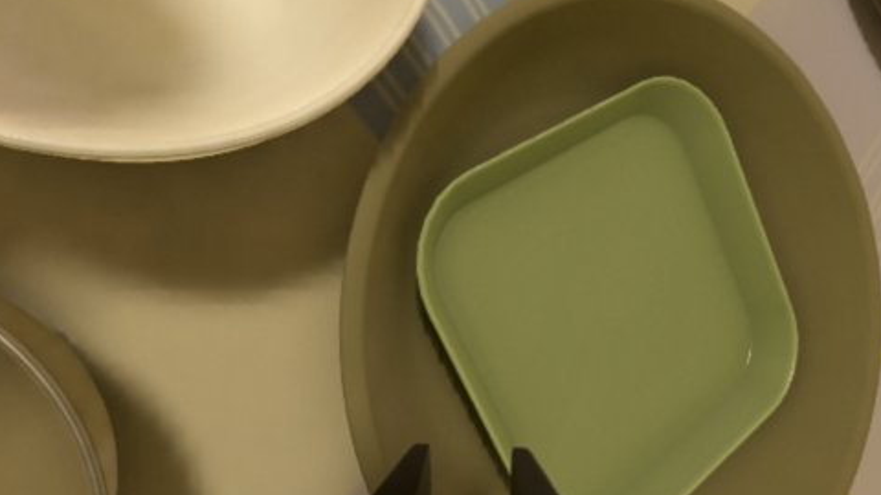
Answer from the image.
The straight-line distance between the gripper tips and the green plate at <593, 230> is 11.2 cm.
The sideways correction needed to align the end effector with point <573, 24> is 2.8 cm right.
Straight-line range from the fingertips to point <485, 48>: 10.5 cm.
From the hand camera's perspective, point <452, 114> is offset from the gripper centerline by 5.3 cm up.
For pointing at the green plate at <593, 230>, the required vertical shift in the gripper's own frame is up.
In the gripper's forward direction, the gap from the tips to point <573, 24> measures 10.5 cm.
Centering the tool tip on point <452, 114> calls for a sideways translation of 0.8 cm left.
